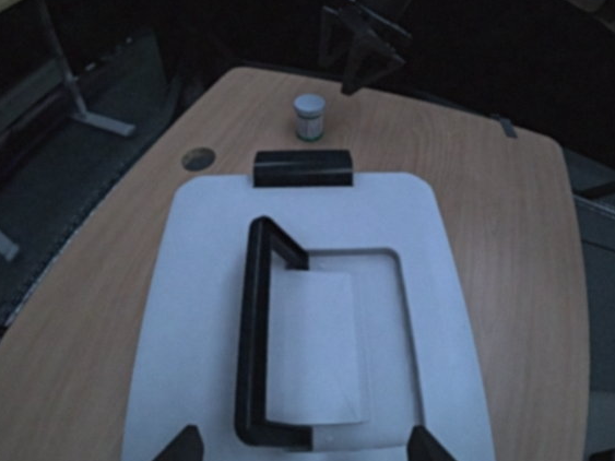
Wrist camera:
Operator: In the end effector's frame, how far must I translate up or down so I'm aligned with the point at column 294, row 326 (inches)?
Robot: It's 0.5 inches down.
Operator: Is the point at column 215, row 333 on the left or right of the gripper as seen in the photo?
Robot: The point at column 215, row 333? left.
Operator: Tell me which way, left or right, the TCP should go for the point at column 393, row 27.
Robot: That's right.
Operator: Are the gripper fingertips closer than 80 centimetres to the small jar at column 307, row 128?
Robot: yes
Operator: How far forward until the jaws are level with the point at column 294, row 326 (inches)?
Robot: 3.0 inches more.
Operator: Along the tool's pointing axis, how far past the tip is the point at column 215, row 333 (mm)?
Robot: That'd be 71 millimetres.
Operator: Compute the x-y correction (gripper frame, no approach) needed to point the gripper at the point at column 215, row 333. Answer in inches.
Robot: You'd move 1.8 inches left and 0.6 inches down.
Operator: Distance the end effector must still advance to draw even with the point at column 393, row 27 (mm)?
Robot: I'd say 329 millimetres.
